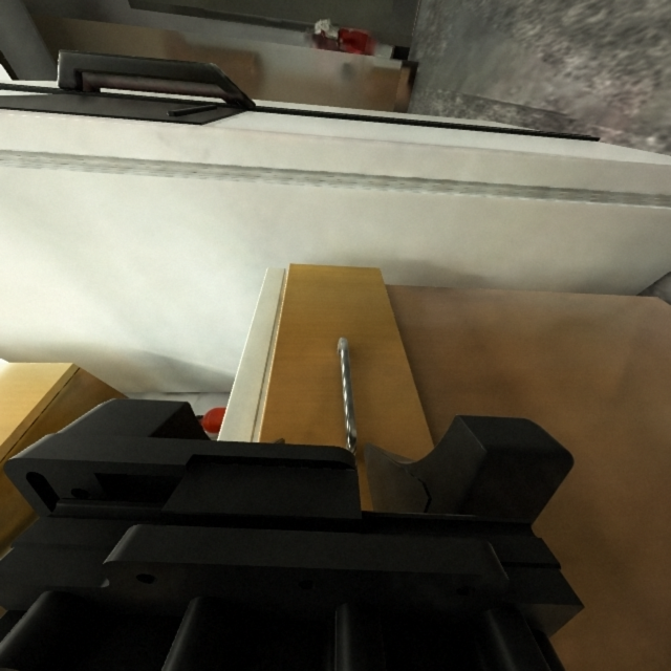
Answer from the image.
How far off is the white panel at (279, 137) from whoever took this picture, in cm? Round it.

About 28 centimetres from the camera.

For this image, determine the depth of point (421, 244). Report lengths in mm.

About 403 millimetres from the camera.

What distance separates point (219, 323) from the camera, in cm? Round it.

About 54 centimetres.

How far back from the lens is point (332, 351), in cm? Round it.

The camera is 24 centimetres from point (332, 351).

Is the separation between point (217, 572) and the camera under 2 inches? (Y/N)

Y

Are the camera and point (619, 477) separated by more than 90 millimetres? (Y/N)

Y

